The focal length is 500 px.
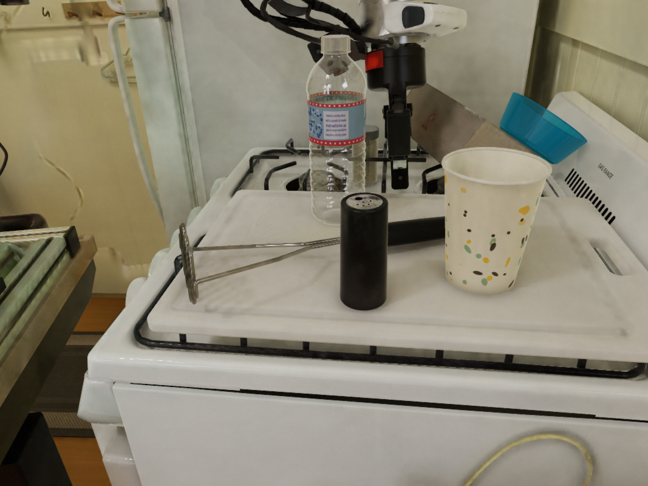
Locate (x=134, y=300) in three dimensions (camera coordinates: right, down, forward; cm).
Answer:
(-19.8, 6.0, 52.7)

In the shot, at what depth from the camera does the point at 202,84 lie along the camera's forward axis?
0.96 m

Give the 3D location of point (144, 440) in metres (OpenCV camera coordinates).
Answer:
(-0.174, 0.191, 0.488)

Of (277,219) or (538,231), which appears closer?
(538,231)

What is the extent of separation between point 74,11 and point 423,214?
1597 mm

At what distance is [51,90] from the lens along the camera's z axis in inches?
71.47

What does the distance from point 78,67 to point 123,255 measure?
758 mm

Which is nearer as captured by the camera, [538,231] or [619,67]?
[538,231]

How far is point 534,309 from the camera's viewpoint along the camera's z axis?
0.42m

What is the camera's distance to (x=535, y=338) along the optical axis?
39.0 centimetres

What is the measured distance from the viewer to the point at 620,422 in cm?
40.8

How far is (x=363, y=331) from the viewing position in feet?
1.32

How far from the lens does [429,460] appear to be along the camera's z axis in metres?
0.45

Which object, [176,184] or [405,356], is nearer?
[405,356]

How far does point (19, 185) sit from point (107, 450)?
1841 millimetres

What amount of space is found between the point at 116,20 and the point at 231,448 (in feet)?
2.64

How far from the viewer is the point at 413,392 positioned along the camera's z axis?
0.42 meters
